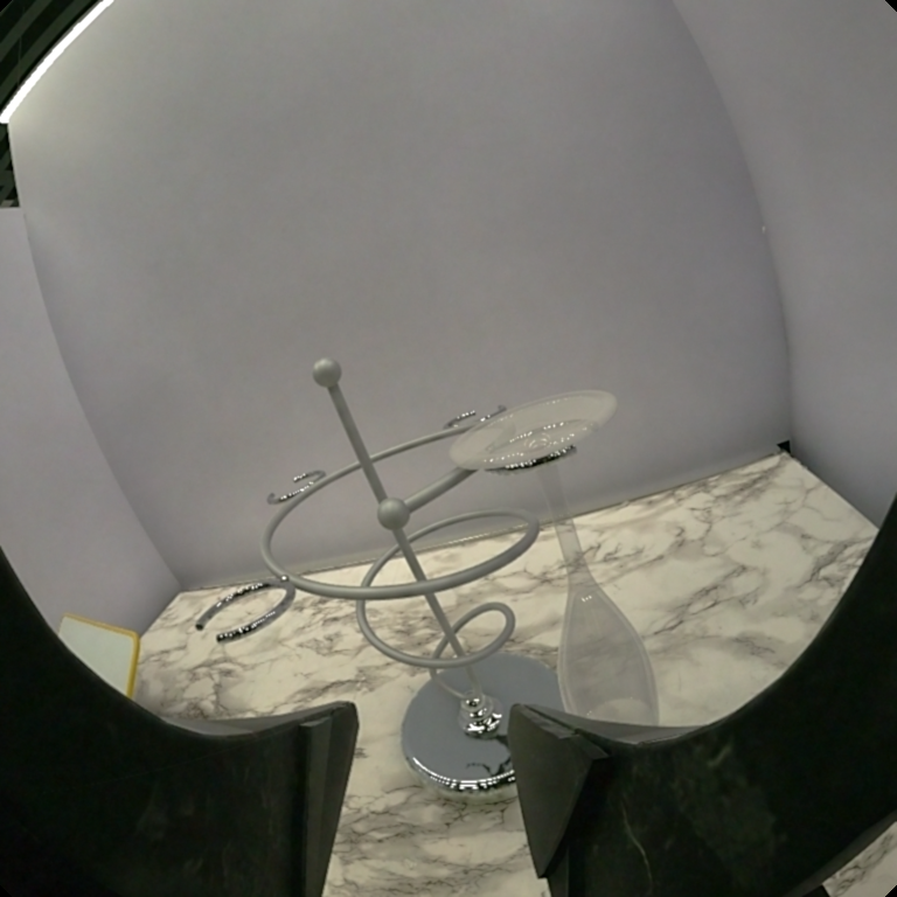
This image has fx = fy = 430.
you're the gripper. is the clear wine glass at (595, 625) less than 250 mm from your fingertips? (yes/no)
Yes.
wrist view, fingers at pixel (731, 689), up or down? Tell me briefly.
Down in the wrist-cam view.
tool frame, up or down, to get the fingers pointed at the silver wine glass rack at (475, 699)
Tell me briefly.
Shift down.
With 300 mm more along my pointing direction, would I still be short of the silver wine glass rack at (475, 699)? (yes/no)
No.
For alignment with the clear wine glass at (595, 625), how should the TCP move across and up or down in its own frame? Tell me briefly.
It's 71 mm to the right and 34 mm down.
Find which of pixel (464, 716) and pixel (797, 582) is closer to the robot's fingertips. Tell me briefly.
Pixel (464, 716) is nearer.
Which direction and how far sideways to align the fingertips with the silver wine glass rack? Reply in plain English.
24 mm to the right to line up with the silver wine glass rack.
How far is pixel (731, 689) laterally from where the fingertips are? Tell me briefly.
For pixel (731, 689): 224 mm to the right.
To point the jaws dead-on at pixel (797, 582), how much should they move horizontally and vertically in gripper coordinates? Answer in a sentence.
Move the gripper 336 mm to the right and 111 mm down.
